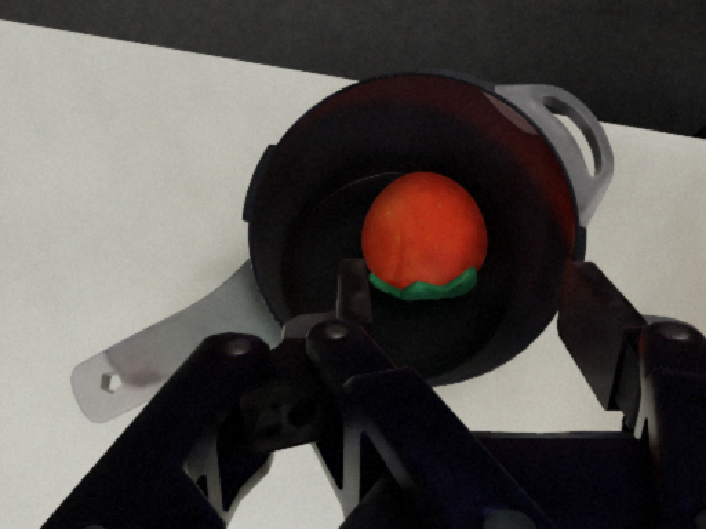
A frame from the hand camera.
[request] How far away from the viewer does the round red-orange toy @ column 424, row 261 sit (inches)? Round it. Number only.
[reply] 10
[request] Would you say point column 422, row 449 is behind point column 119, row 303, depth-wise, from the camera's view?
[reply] nope
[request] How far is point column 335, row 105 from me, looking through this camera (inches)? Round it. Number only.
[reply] 9
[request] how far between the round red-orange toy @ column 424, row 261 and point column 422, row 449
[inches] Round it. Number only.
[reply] 7
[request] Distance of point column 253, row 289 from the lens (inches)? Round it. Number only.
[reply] 9
